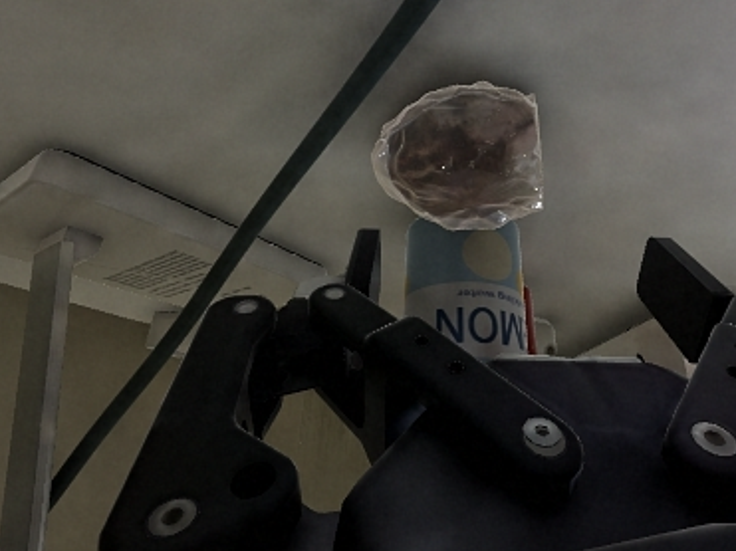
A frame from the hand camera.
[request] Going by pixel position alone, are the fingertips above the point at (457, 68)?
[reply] No.
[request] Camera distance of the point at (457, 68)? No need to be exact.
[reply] 7 in, roughly.
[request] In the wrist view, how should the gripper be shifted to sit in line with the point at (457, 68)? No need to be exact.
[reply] Slide 1 in to the left and 2 in up.
